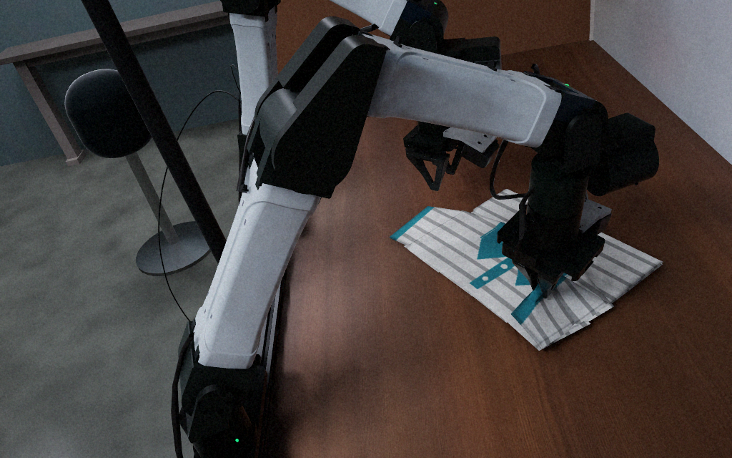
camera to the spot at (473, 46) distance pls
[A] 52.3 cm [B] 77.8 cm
B
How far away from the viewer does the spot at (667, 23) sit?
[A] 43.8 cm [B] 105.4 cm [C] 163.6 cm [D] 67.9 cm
B
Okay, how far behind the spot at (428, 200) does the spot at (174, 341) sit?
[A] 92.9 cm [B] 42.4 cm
A
